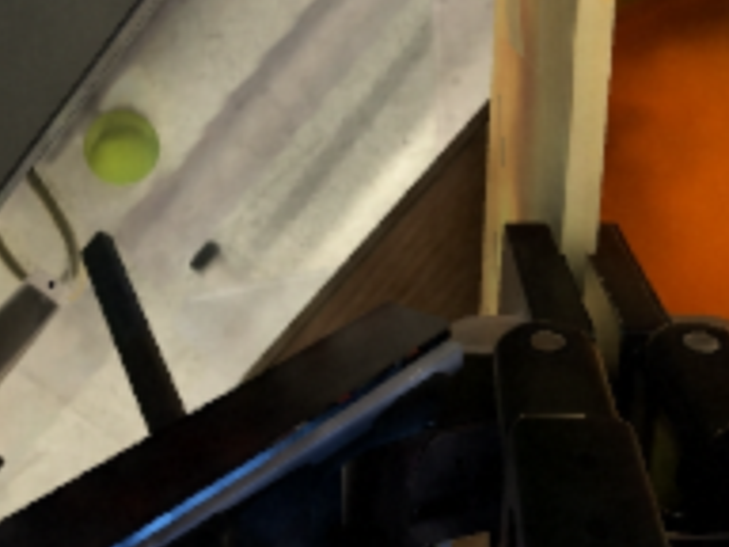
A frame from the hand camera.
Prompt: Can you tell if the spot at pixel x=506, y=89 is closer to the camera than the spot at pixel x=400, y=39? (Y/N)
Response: Y

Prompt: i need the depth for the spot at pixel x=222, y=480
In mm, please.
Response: Somewhere near 97 millimetres.

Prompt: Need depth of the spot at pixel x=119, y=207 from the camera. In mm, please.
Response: Its depth is about 980 millimetres.

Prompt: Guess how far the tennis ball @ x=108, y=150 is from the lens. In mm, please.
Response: Looks like 895 millimetres.

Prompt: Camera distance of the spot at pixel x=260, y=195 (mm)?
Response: I'd estimate 974 millimetres.

